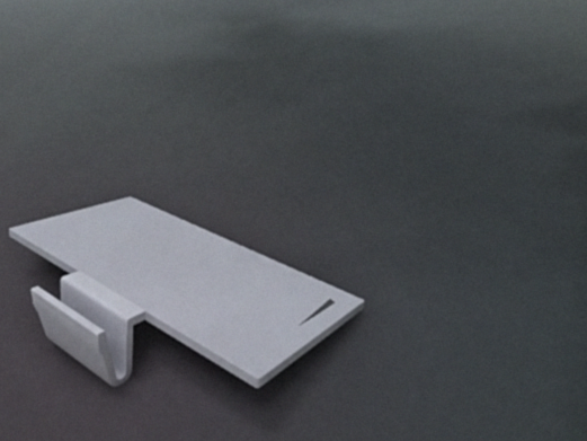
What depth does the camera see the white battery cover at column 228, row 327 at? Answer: 6.7 centimeters
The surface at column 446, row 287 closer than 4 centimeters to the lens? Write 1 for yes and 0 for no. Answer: 0
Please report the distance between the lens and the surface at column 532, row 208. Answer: 9.6 centimeters
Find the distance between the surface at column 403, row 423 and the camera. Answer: 6.3 centimeters
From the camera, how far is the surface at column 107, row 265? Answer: 7.7 centimeters
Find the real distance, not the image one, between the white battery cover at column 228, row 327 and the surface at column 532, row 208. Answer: 5.9 centimeters
